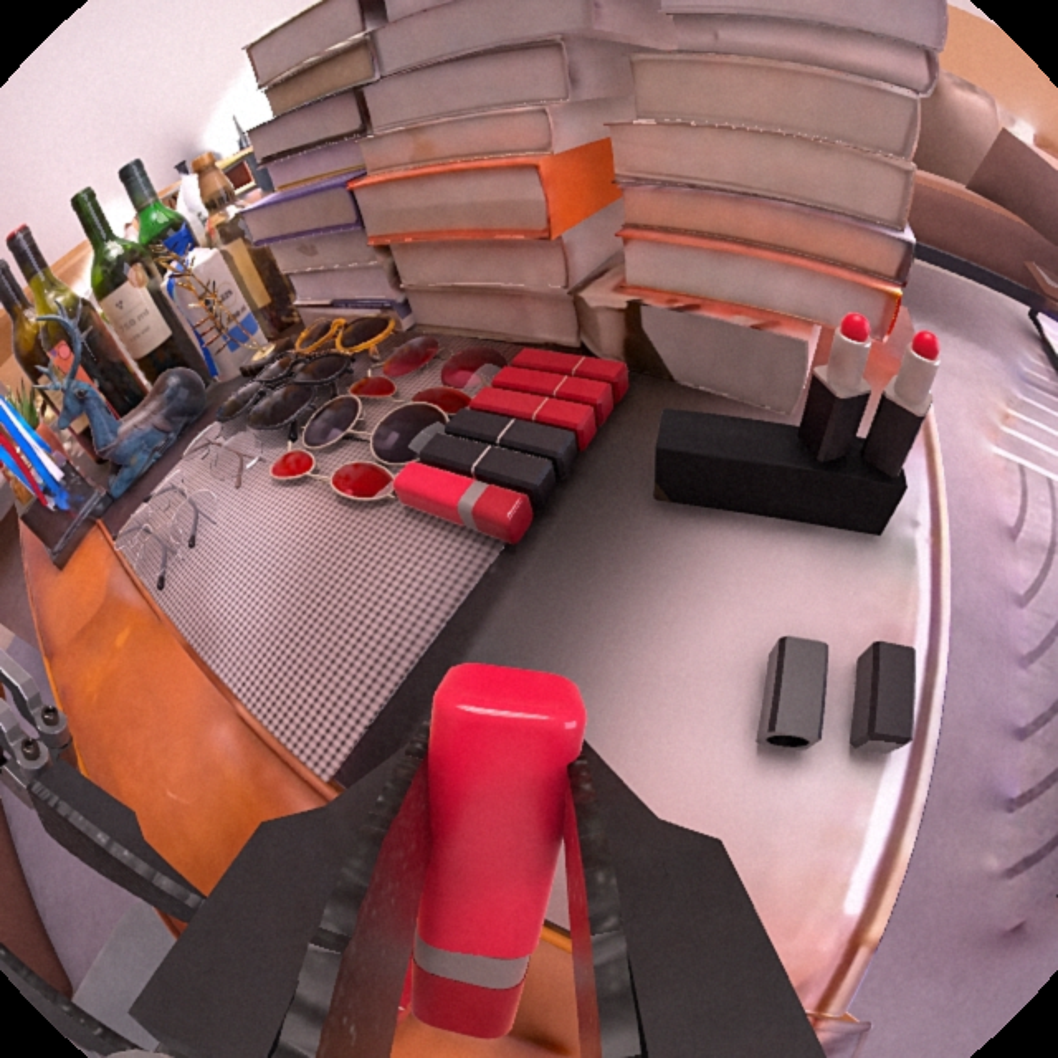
I'd like the distance from the camera to the clear glasses seen at column 166, row 549. Roughly is fine.

Approx. 0.28m.

I'd like the distance from the camera to the lipstick seen at column 838, row 414. Roughly is fine.

Approx. 0.16m.

I'd like the distance from the camera to the book seen at column 703, row 93. Roughly is fine.

Approx. 0.17m.

I'd like the distance from the camera to the red lipstick seen at column 478, row 508. Roughly is fine.

Approx. 0.22m.

How long is the red lipstick seen at column 478, row 508 from one end to the other? Roughly is fine.

Approx. 0.04m.

